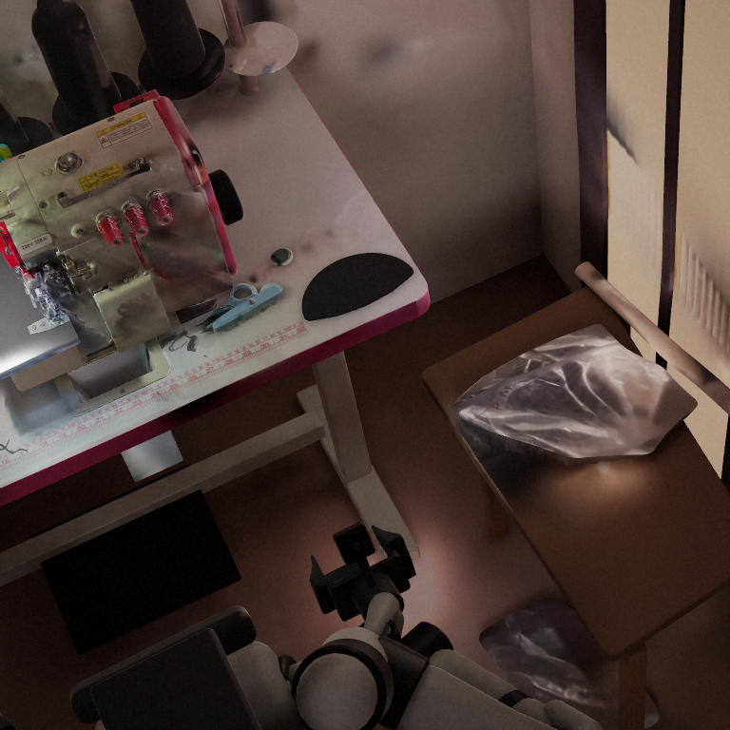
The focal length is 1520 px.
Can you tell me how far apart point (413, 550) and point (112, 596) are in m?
0.52

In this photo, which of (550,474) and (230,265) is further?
(550,474)

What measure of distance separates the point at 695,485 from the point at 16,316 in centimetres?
93.7

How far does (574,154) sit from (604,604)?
88.1 centimetres

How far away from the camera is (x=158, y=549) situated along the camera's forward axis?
260.4cm

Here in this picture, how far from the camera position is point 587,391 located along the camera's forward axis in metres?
2.12

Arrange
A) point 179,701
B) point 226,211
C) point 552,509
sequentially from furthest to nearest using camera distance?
1. point 552,509
2. point 226,211
3. point 179,701

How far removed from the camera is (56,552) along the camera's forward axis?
2.60m

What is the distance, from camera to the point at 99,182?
71.92 inches

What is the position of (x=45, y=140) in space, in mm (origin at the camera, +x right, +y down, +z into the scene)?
(-440, -309, 2094)

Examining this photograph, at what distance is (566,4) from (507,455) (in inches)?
27.79

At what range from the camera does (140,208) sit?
183.1cm

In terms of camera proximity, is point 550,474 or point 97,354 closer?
point 97,354

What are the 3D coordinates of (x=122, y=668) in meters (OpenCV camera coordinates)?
(-0.221, 0.276, 1.384)

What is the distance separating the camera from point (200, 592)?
257.3 cm

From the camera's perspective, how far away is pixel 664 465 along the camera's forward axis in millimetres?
2117

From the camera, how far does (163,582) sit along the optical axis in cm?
258.1
